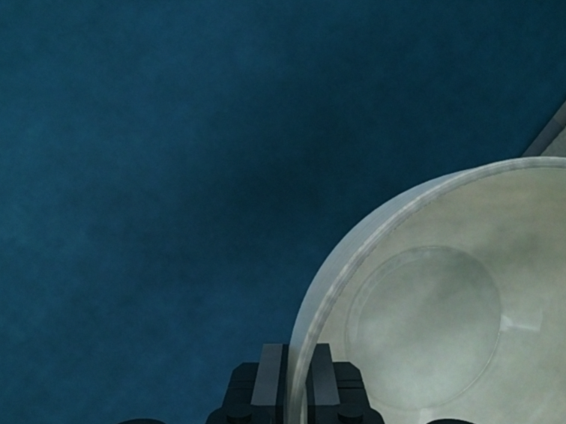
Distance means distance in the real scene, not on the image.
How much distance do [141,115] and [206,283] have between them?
69 mm

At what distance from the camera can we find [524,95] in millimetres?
250

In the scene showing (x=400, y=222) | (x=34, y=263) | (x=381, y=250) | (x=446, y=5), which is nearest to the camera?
(x=400, y=222)

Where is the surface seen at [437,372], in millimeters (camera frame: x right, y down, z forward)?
(51, 53, 196)

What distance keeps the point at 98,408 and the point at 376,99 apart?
164mm

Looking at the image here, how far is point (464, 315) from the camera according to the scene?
195 millimetres

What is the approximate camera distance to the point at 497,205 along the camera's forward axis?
0.17 metres

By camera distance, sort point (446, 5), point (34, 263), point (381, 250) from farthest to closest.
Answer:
point (446, 5), point (34, 263), point (381, 250)

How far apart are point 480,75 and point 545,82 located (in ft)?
0.10

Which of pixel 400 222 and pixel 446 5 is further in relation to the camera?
pixel 446 5

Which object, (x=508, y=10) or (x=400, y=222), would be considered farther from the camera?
(x=508, y=10)

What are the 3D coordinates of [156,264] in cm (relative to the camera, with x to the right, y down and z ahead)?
(-4.9, 2.0, 22.7)

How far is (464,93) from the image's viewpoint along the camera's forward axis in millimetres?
245

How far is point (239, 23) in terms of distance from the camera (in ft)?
0.73

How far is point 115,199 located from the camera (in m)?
0.22

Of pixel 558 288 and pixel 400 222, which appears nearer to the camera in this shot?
pixel 400 222

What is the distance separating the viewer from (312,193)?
23.6cm

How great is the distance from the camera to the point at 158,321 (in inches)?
9.06

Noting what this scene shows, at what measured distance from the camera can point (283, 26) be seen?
0.23 meters

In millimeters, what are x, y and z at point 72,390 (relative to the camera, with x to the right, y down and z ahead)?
(-81, 68, 227)

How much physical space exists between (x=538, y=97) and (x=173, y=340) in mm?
183

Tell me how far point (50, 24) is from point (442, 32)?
150mm

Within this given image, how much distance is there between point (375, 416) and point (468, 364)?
0.10m
